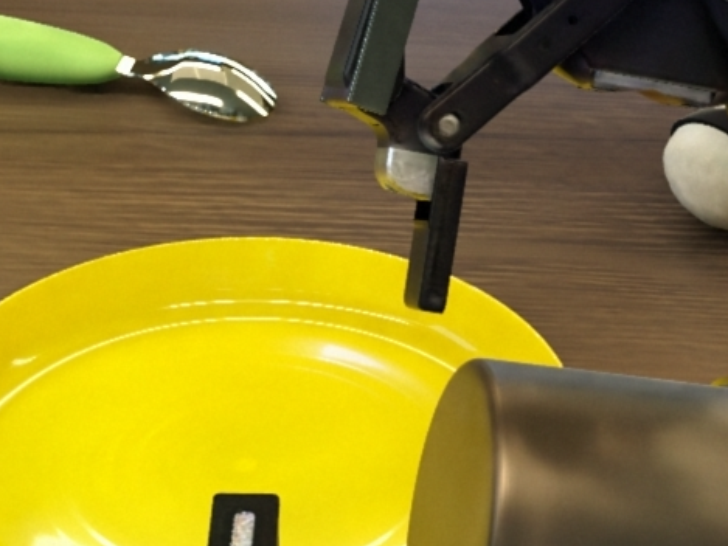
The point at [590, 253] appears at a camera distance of 43 inches.
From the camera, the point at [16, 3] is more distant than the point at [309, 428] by 9 inches.
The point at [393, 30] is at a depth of 33 inches.
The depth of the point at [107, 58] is 46 inches.
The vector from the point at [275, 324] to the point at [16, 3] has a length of 9 inches.
